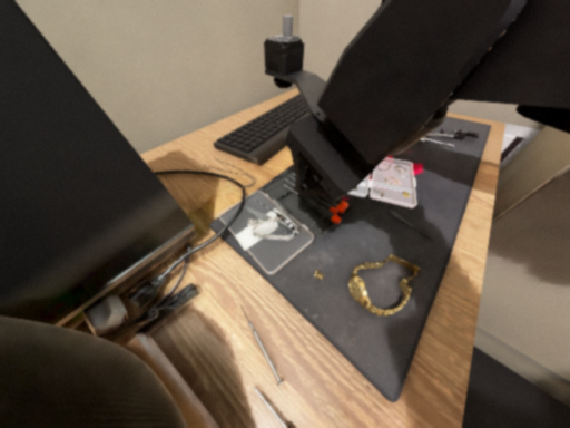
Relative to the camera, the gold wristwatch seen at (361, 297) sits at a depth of 17.3 centimeters.
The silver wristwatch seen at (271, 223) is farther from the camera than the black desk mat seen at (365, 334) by 7.5 centimeters.
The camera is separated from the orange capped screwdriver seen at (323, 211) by 25.5 centimeters.
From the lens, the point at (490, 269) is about 44.5 centimeters away.
